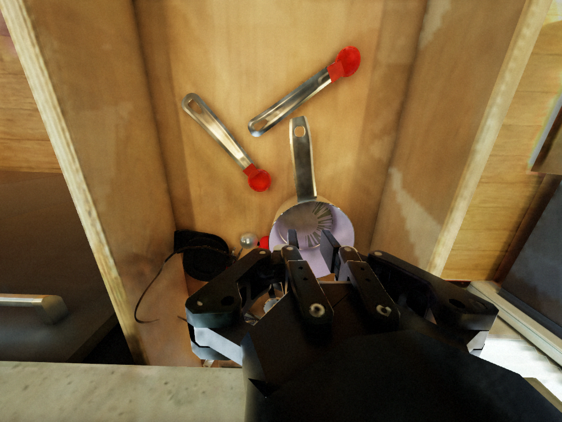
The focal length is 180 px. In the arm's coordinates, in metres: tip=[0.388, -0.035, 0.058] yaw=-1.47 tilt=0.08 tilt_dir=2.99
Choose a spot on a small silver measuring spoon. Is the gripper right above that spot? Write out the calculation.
Small silver measuring spoon: at (249, 240)
Spot straight below the gripper: (302, 217)
Error right in the image ≈ -0.061 m
Error up in the image ≈ -0.027 m
Image right, in the arm's axes = (cos(yaw), sin(yaw)) = (cos(-1.47), sin(-1.47)) = (0.101, -0.995)
Image up, in the arm's axes = (-sin(yaw), cos(yaw)) = (0.995, 0.101)
Move = error right × image right + error up × image up = -0.061 × (0.101, -0.995) + (-0.027) × (0.995, 0.101) = (-0.033, 0.058) m
New position = tip + move = (0.388, -0.035) + (-0.033, 0.058) = (0.355, 0.023) m
Distance to move = √((-0.033)² + 0.058²) = 0.067 m
Lined up (within 0.02 m)? 0.067 ≥ 0.02, so no
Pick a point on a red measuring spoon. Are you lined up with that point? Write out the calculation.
Red measuring spoon: at (330, 74)
Spot straight below the gripper: (302, 217)
Error right in the image ≈ 0.014 m
Error up in the image ≈ 0.139 m
Image right, in the arm's axes = (cos(yaw), sin(yaw)) = (cos(-1.47), sin(-1.47)) = (0.101, -0.995)
Image up, in the arm's axes = (-sin(yaw), cos(yaw)) = (0.995, 0.101)
Move = error right × image right + error up × image up = 0.014 × (0.101, -0.995) + 0.139 × (0.995, 0.101) = (0.140, 0.000) m
New position = tip + move = (0.388, -0.035) + (0.140, 0.000) = (0.528, -0.035) m
Distance to move = √(0.140² + 0.000²) = 0.140 m
Lined up (within 0.02 m)? 0.140 ≥ 0.02, so no
